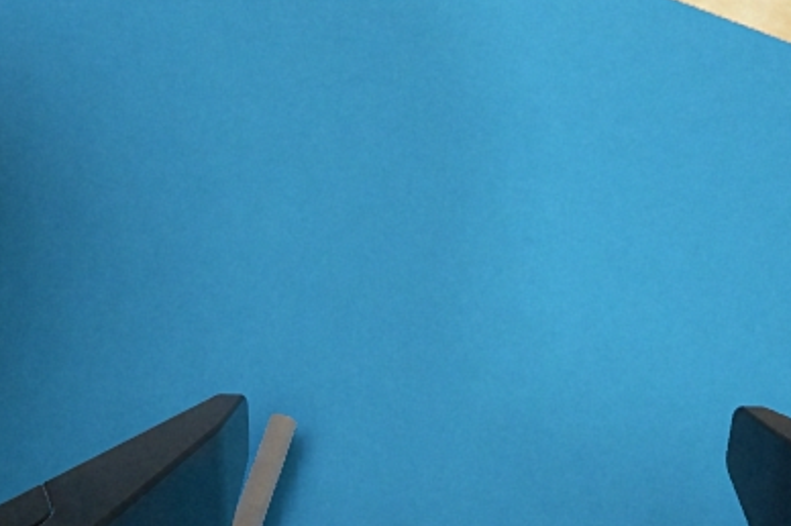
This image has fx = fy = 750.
Relative to the end effector, pixel column 264, row 482 falls on the left.
In the wrist view, the vertical jog that puts the tool tip in line with pixel column 264, row 482 is 31 millimetres down.
Ignoring sideways offset, pixel column 264, row 482 is ahead of the fingertips along the approach axis by 36 millimetres.
